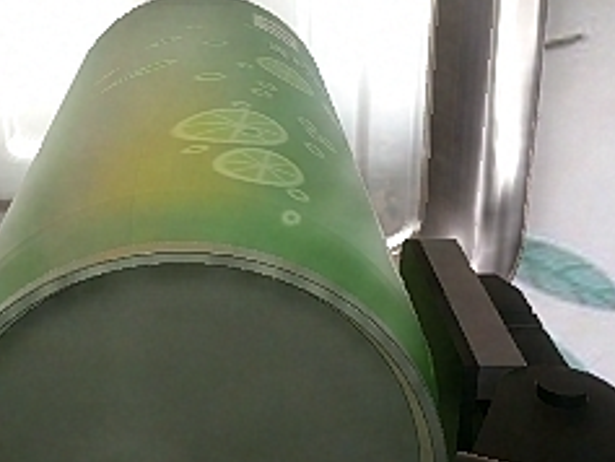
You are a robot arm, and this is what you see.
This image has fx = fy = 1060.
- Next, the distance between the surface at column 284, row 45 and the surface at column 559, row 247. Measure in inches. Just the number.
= 4.9
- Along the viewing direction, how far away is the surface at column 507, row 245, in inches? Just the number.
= 10.7
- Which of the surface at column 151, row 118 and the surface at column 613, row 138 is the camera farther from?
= surface at column 613, row 138
